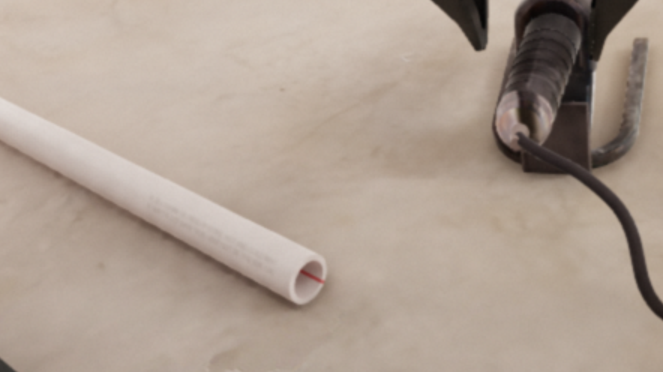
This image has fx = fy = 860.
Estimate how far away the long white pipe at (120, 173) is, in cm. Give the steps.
Physical size ≈ 3.1 cm
Opposite edges: (108, 199), (127, 160)
Size in the image = √((127 - 108)² + (199 - 160)²) = 43 px
Distance = focal length · physical size / size in the image = 860 · 3.1 / 43 = 62.0 cm
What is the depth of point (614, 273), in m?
0.501
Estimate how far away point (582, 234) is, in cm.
53.2
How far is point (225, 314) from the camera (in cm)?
52.0
